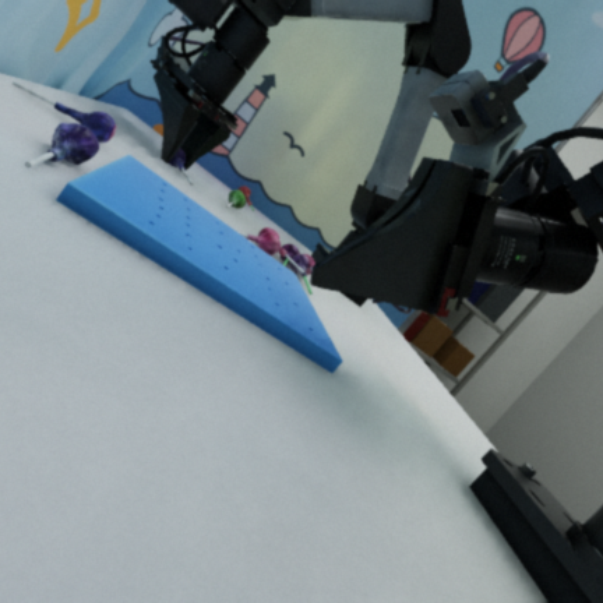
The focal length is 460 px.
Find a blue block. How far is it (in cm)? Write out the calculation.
Pixel: (260, 293)
Endpoints: (86, 173), (321, 320)
Size in the image = √((321 − 86)² + (320 − 173)²) = 277 px
Physical size ≈ 19.3 cm
Distance = focal length × physical size ÷ size in the image = 460 × 19.3 ÷ 277 = 32.1 cm
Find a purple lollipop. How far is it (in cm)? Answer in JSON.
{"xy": [69, 147], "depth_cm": 29.3}
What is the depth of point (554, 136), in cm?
32.1
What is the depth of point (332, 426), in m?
0.24
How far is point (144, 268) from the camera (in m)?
0.24
